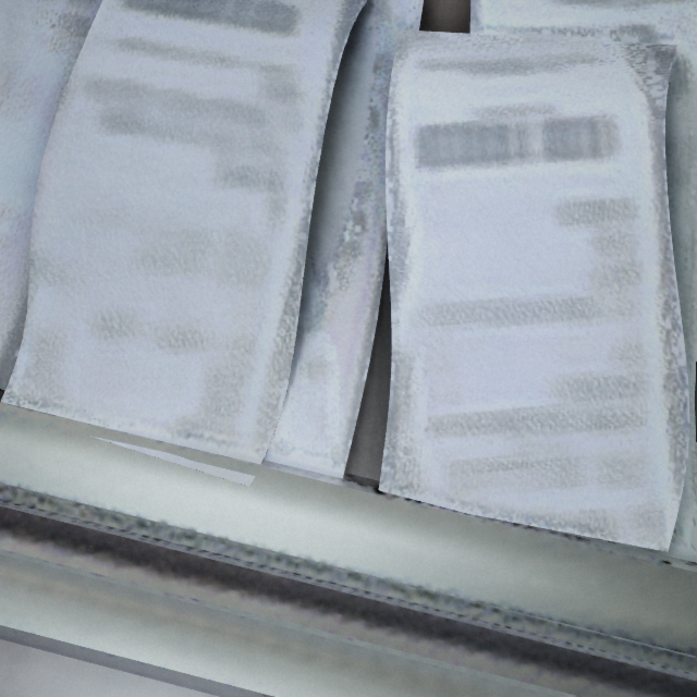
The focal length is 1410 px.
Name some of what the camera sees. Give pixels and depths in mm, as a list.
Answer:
- white order ticket (132, 145): 303 mm

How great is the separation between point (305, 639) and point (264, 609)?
1.0 cm

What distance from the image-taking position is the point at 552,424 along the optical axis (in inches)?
11.79

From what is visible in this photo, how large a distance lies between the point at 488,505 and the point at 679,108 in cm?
9.7

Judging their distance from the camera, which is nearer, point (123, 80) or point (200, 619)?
point (200, 619)

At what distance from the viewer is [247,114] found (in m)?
0.304

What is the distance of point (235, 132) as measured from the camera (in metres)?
0.303

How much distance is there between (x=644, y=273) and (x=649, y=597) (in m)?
0.067

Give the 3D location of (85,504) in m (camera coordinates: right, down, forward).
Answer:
(-0.057, 0.034, 0.306)

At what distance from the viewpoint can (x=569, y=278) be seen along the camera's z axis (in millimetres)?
297

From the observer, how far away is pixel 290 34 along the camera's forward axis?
0.310m

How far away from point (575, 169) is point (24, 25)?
0.424 ft

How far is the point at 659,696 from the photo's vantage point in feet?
0.902

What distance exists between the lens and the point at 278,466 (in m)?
0.304

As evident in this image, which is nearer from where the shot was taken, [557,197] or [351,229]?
[557,197]

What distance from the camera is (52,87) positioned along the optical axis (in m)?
0.320

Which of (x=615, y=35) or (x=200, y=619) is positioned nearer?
(x=200, y=619)

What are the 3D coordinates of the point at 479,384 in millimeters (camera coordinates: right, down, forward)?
(28, 8, 301)
